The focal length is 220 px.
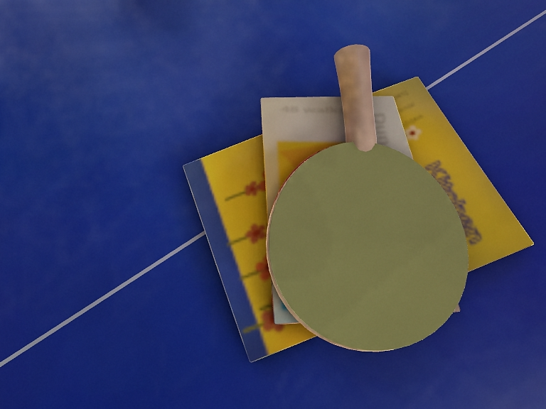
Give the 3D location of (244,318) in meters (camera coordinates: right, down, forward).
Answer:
(-0.023, 0.094, 0.184)

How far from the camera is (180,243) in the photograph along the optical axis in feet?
0.73

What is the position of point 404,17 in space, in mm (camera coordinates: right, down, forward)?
(166, -237, 283)

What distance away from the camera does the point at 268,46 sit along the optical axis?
276 mm

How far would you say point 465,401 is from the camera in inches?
7.37

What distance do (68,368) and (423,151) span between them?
383 mm

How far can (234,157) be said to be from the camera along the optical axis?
0.721 ft

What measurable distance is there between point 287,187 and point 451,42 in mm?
290

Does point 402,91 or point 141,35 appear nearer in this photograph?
point 402,91

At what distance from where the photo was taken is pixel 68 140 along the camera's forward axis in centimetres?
25.0

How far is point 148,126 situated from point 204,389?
0.27m

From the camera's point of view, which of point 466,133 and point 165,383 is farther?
point 466,133

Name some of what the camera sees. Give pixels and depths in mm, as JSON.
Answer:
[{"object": "table tennis paddle", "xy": [396, 255], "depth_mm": 168}]

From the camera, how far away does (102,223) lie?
0.23m

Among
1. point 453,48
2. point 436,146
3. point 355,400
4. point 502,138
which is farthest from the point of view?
point 453,48

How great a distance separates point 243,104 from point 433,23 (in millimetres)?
261

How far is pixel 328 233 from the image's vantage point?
172mm

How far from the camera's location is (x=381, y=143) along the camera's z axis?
0.21 metres
